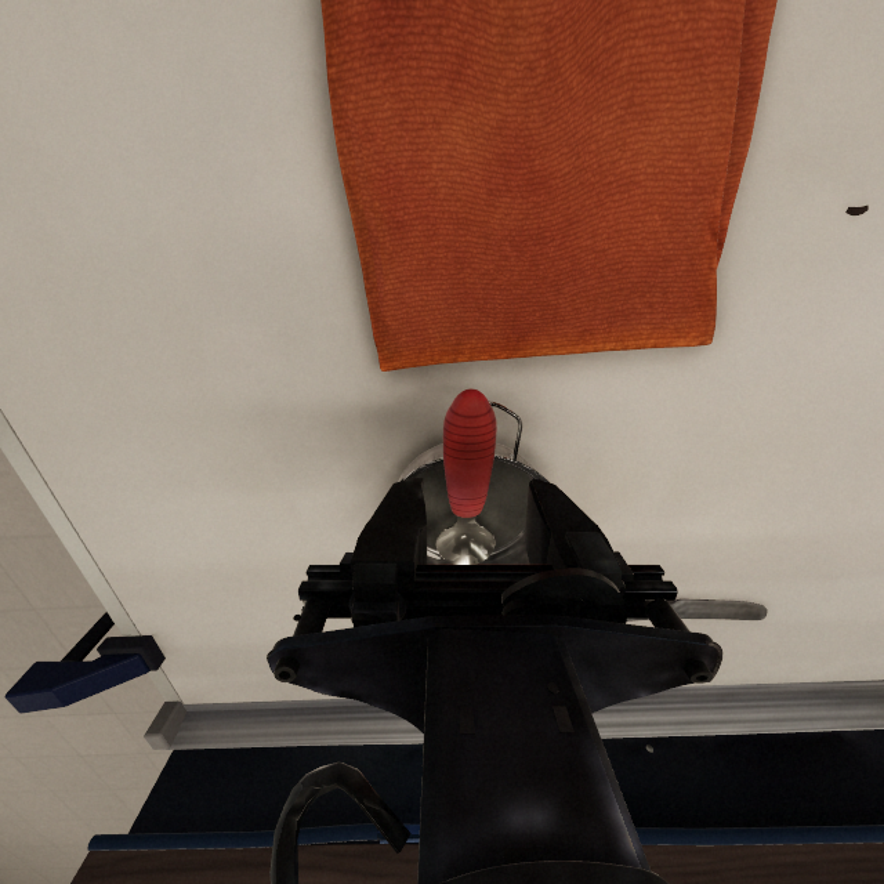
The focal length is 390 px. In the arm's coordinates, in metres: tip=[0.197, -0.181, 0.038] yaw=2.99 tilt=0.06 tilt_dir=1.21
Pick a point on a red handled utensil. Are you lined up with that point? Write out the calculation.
Red handled utensil: at (475, 427)
Going straight down, the gripper lands at: (469, 465)
Gap right in the image ≈ 0.002 m
Gap up in the image ≈ 0.023 m
Image right, in the arm's axes = (cos(yaw), sin(yaw)) = (cos(2.99), sin(2.99)) = (-0.989, 0.151)
Image up, in the arm's axes = (-sin(yaw), cos(yaw)) = (-0.151, -0.989)
Move = gap right × image right + gap up × image up = 0.002 × (-0.989, 0.151) + 0.023 × (-0.151, -0.989) = (-0.005, -0.022) m
New position = tip + move = (0.197, -0.181) + (-0.005, -0.022) = (0.192, -0.203) m
Length of the move = √((-0.005)² + (-0.022)²) = 0.023 m
Lined up (within 0.02 m)? 0.023 ≥ 0.02, so no
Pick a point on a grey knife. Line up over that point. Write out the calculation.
Grey knife: at (747, 613)
Going straight down, the gripper lands at: (469, 465)
Gap right in the image ≈ 0.196 m
Gap up in the image ≈ -0.140 m
Image right, in the arm's axes = (cos(yaw), sin(yaw)) = (cos(2.99), sin(2.99)) = (-0.989, 0.151)
Image up, in the arm's axes = (-sin(yaw), cos(yaw)) = (-0.151, -0.989)
Move = gap right × image right + gap up × image up = 0.196 × (-0.989, 0.151) + (-0.140) × (-0.151, -0.989) = (-0.173, 0.168) m
New position = tip + move = (0.197, -0.181) + (-0.173, 0.168) = (0.024, -0.013) m
Length of the move = √((-0.173)² + 0.168²) = 0.241 m
Already lined up (within 0.02 m)? 0.241 ≥ 0.02, so no
